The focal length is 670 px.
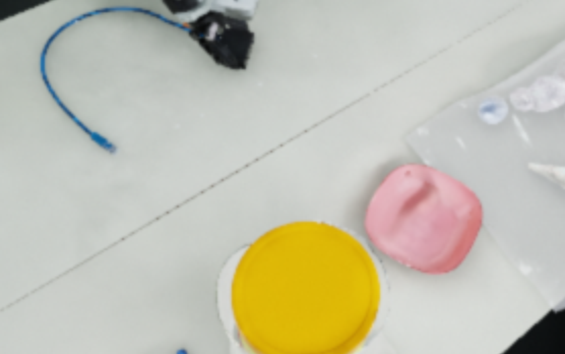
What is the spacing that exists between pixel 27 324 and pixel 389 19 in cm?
65.6

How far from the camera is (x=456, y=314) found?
825 millimetres

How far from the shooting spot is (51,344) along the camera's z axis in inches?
32.32

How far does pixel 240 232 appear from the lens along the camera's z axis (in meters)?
0.880

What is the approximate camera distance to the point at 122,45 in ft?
3.335

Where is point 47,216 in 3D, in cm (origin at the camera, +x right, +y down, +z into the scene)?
(-28.9, 4.9, 89.4)

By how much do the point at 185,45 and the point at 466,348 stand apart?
586 mm

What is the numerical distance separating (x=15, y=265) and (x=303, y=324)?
41.8 cm

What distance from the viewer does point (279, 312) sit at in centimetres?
62.6

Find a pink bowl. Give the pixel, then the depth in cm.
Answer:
(423, 222), 87.8 cm

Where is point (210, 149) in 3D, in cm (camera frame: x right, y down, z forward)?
(-9.4, -3.8, 93.6)

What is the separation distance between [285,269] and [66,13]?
60.9 cm

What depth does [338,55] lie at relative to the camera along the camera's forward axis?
100.7 centimetres

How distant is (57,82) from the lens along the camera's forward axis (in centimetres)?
98.8

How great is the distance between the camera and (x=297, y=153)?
93.2 cm

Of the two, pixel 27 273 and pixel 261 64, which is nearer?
pixel 27 273
